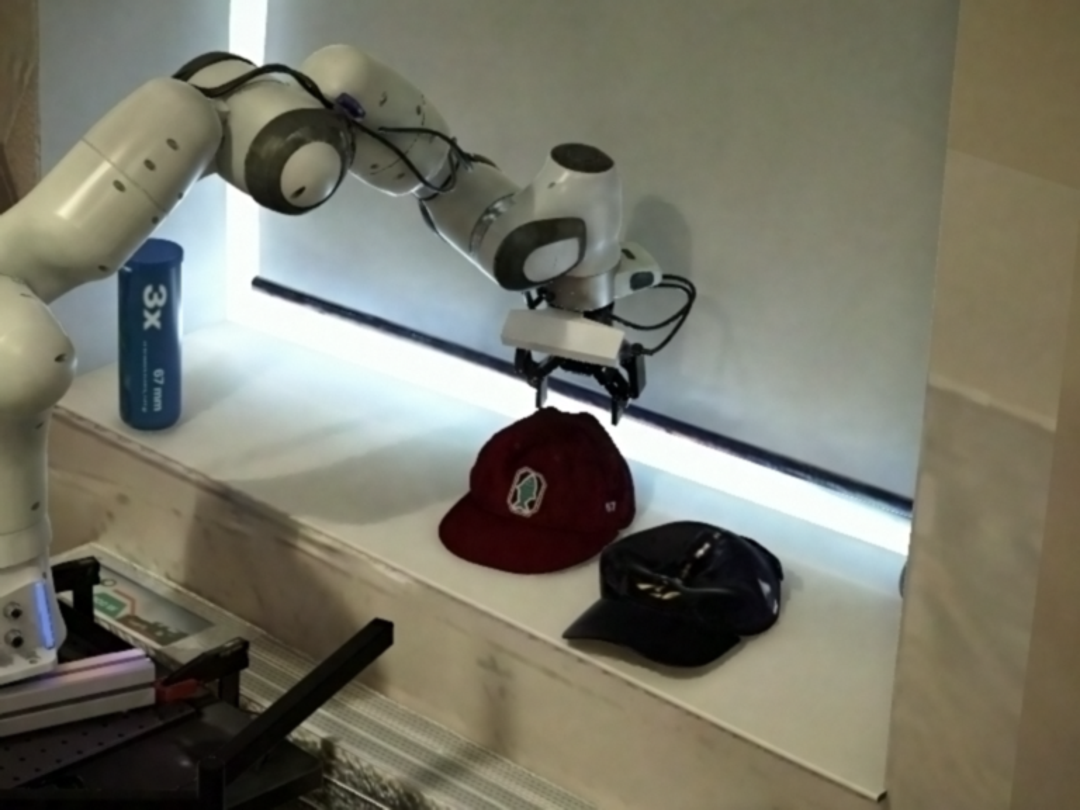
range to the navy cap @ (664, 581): 3.2 m
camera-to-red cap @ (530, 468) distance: 3.4 m
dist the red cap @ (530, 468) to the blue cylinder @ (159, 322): 0.5 m
